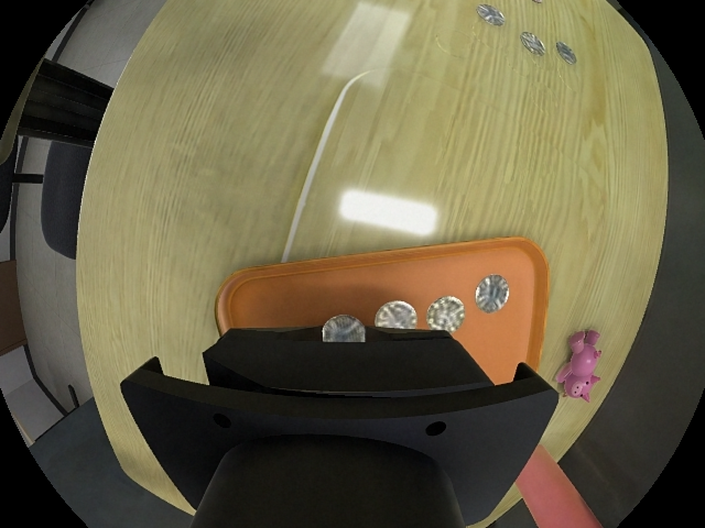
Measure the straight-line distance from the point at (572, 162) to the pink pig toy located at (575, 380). 176 mm
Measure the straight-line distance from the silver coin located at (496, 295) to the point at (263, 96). 193 mm
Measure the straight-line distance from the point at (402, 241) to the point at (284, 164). 81 mm
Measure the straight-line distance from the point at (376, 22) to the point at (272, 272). 182 mm
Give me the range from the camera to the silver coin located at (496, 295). 144 mm
